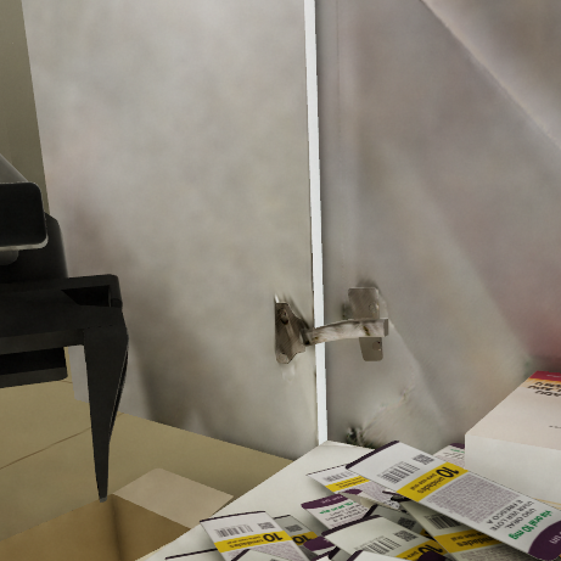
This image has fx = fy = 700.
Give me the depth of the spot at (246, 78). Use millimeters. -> 522 millimeters
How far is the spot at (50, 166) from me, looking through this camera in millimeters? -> 694 millimeters
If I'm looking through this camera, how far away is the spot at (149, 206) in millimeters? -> 610 millimeters
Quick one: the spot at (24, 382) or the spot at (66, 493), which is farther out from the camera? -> The spot at (66, 493)
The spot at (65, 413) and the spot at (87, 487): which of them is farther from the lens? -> The spot at (65, 413)
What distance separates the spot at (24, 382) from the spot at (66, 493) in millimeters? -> 468 millimeters
